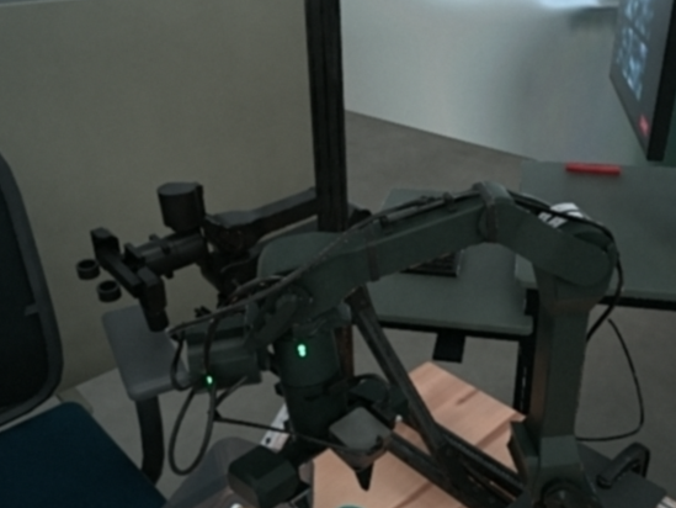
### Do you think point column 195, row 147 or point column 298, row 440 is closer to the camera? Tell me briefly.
Looks like point column 298, row 440.

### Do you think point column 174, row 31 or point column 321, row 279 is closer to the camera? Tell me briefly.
Looks like point column 321, row 279.

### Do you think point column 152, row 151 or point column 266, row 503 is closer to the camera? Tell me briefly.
Looks like point column 266, row 503.

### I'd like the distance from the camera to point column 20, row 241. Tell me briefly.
It's roughly 1.21m from the lens.

